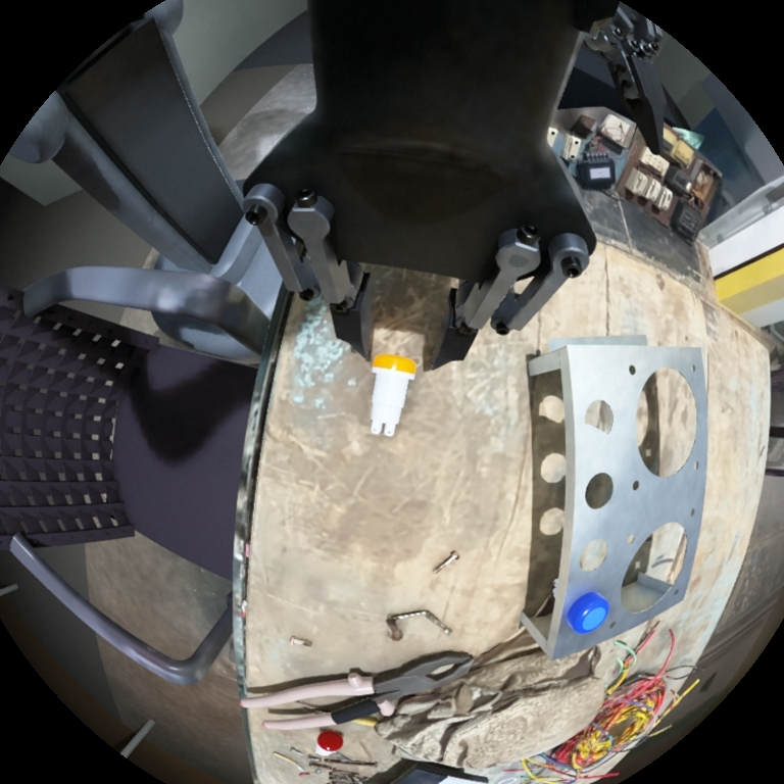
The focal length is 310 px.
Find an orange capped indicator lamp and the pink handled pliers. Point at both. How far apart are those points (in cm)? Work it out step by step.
Orange capped indicator lamp: pixel (394, 370), depth ≈ 18.3 cm
Pink handled pliers: pixel (408, 683), depth ≈ 17.7 cm
Offset in the image plane ≈ 25.3 cm
Depth offset = 18.3 - 17.7 = 0.6 cm
Total distance = √(offset in the image plane² + depth offset²) = √(25.3² + 0.6²) = 25.3 cm
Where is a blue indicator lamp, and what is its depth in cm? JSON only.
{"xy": [587, 622], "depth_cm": 12.3}
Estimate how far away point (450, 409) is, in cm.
20.8
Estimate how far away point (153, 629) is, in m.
0.86
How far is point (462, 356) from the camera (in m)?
0.14
